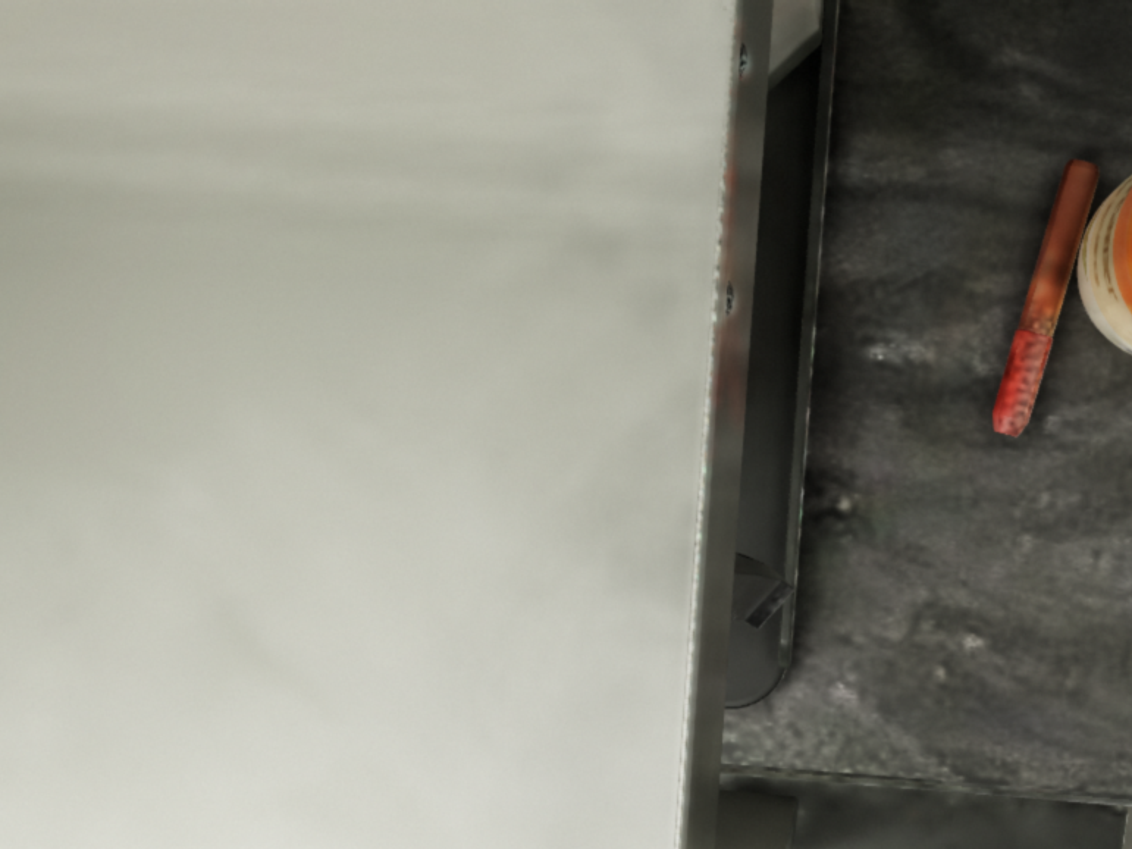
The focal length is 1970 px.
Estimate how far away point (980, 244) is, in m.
0.78
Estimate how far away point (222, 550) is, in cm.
35.3
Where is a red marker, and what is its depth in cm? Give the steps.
Pixel: (1056, 235)
Edge pixels: (1006, 434), (1083, 160)
Size in pixels = sqrt((1083 - 1006)**2 + (434 - 160)**2) = 285 px
True size ~ 11.0 cm
Depth = focal length * true size / size in pixels = 1970 * 11.0 / 285 = 76.0 cm
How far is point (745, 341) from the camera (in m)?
0.44
